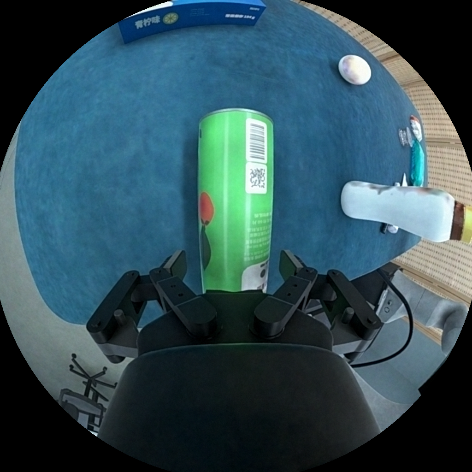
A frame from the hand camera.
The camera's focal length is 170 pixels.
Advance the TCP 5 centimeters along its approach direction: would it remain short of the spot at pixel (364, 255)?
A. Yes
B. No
A
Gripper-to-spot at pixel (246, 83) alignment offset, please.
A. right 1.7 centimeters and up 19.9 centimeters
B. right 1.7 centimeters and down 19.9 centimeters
A
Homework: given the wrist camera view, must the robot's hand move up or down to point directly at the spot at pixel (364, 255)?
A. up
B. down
B
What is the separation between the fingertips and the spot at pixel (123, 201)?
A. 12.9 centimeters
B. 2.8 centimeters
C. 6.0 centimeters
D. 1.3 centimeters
A
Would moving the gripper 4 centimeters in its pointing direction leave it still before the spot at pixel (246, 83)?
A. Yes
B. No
A
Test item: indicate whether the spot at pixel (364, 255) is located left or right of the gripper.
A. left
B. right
B
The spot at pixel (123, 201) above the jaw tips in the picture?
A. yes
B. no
A
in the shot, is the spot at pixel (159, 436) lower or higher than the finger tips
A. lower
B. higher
A
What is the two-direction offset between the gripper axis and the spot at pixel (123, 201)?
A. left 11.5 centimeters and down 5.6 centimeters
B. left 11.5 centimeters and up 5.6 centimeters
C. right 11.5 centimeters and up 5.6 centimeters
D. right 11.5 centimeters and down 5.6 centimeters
B
